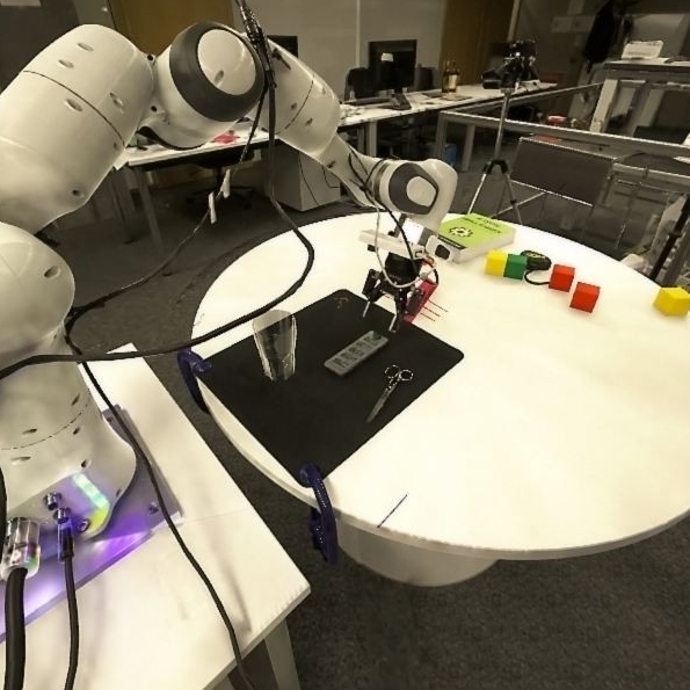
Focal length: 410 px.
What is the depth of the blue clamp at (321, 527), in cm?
63.7
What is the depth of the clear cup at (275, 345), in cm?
73.6
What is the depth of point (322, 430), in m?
0.685
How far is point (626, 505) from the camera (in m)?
0.578
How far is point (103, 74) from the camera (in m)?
0.417
